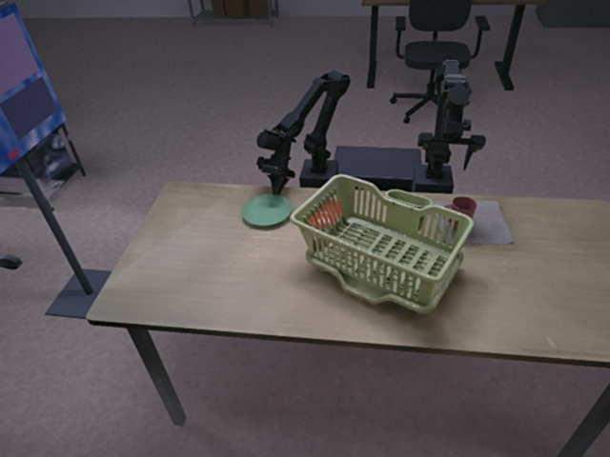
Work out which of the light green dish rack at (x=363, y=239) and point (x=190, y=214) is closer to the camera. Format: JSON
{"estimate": "light green dish rack at (x=363, y=239)"}
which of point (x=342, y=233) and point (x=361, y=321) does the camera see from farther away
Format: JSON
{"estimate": "point (x=342, y=233)"}
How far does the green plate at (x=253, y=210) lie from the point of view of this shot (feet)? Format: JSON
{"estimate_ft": 5.4}
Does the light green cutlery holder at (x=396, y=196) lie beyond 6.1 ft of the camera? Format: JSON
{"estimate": false}
